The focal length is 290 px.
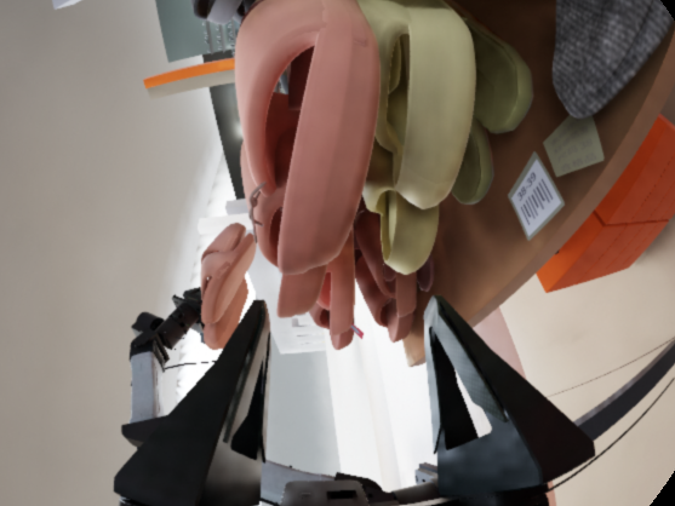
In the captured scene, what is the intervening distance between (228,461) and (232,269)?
53.4 cm

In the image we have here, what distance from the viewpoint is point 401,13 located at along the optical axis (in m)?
0.098

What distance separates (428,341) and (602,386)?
107.4 cm

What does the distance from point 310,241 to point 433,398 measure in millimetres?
77

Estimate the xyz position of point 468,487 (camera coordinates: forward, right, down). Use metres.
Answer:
(0.066, 0.044, 0.076)

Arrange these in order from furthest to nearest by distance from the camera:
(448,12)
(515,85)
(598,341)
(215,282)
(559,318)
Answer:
(559,318)
(598,341)
(215,282)
(515,85)
(448,12)

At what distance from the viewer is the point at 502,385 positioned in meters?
0.064

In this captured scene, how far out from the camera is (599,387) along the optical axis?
0.620m

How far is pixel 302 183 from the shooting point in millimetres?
78

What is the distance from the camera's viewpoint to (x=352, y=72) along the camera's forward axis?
73mm

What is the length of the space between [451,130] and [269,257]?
0.164 m

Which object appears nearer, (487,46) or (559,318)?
(487,46)

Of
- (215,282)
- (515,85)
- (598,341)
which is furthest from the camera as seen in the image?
(598,341)

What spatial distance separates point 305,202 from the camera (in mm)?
81

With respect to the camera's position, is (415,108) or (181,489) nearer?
(181,489)

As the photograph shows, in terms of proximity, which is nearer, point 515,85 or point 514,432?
point 514,432

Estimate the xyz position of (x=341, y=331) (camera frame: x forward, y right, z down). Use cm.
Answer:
(31.8, 0.5, 8.8)

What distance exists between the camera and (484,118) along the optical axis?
0.178 meters

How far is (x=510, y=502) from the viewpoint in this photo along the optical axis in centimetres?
4.8

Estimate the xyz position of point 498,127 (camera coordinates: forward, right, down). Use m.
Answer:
(0.162, 0.110, -0.083)

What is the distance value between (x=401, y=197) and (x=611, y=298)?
3.148 ft

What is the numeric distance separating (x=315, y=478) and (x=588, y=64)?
44.3 cm

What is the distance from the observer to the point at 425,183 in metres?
0.116
